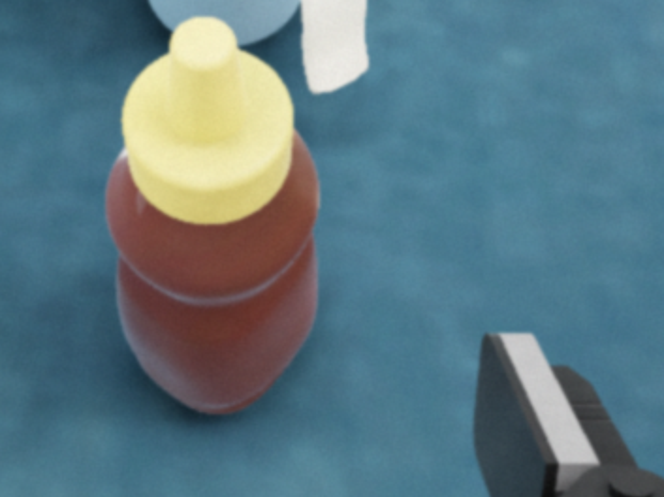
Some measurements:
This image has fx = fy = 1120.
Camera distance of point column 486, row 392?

Around 173 millimetres.

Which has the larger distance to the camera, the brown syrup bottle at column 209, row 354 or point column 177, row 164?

The brown syrup bottle at column 209, row 354.

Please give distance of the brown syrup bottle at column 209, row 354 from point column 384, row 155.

Around 130 millimetres.

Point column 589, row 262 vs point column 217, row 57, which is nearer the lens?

Point column 217, row 57.

